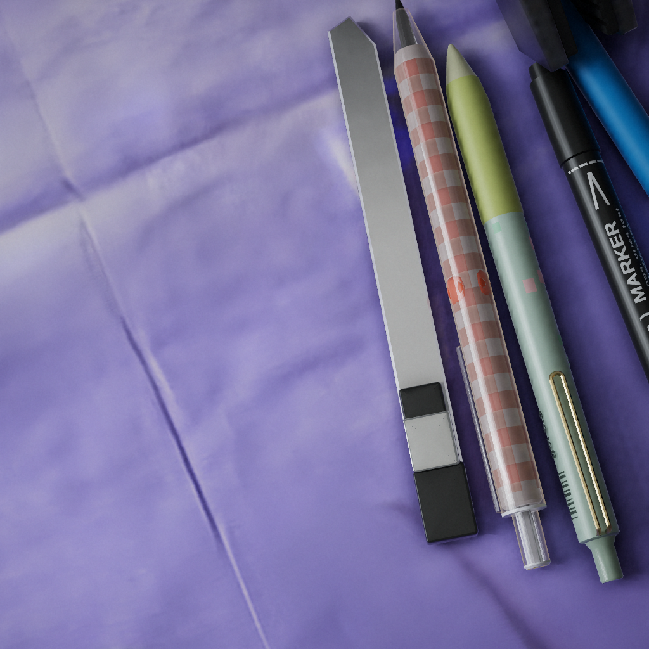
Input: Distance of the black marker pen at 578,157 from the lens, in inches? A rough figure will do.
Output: 14 in.
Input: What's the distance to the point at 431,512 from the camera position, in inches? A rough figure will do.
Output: 13 in.
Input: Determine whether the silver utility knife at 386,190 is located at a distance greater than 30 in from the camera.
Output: No.
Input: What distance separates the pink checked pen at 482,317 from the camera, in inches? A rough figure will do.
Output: 14 in.
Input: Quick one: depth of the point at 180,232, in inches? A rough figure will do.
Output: 14 in.
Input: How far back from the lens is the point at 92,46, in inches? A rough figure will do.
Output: 15 in.
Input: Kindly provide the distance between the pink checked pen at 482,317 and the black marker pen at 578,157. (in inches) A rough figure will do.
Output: 2 in.
